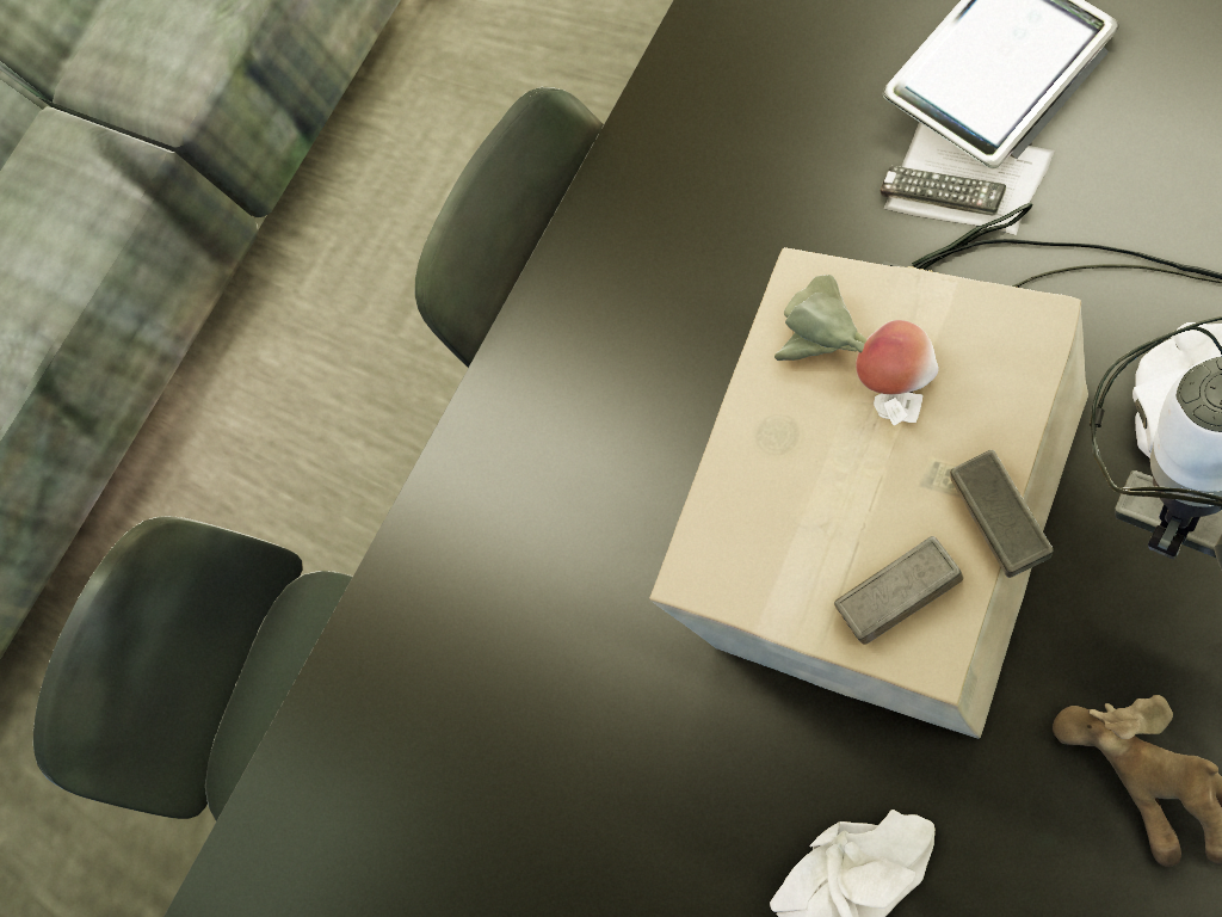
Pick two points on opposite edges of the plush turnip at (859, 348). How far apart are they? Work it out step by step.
Real span ≈ 18.9 cm
Endpoints: (785, 307), (925, 385)
Apparent span = √((925 − 785)² + (385 − 307)²) = 160 px
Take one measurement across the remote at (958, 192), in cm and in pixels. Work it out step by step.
Real span ≈ 16.7 cm
Endpoints: (883, 181), (1002, 200)
Apparent span = √((1002 − 883)² + (200 − 181)²) = 121 px
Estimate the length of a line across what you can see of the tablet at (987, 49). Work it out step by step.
Real span ≈ 20.7 cm
Endpoints: (948, 15), (1058, 109)
Apparent span = √((1058 − 948)² + (109 − 15)²) = 145 px
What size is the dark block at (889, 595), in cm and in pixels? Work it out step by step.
Real span ≈ 12.6 cm
Endpoints: (847, 624), (949, 556)
Apparent span = √((949 − 847)² + (624 − 556)²) = 123 px
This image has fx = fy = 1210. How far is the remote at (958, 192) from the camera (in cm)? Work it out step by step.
Depth = focal length × real span / apparent span = 1210 × 16.7 / 121 = 167.0 cm
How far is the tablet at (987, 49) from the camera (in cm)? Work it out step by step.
Depth = focal length × real span / apparent span = 1210 × 20.7 / 145 = 172.7 cm
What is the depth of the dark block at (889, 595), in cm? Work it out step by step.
Depth = focal length × real span / apparent span = 1210 × 12.6 / 123 = 124.0 cm
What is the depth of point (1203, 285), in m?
1.538
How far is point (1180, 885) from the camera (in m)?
1.326
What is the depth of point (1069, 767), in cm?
140.4
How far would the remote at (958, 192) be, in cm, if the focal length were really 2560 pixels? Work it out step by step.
Depth = focal length × real span / apparent span = 2560 × 16.7 / 121 = 353.3 cm
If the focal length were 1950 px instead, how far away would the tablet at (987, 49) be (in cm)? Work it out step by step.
Depth = focal length × real span / apparent span = 1950 × 20.7 / 145 = 278.4 cm
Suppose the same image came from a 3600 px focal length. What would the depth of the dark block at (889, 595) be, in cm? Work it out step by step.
Depth = focal length × real span / apparent span = 3600 × 12.6 / 123 = 368.8 cm
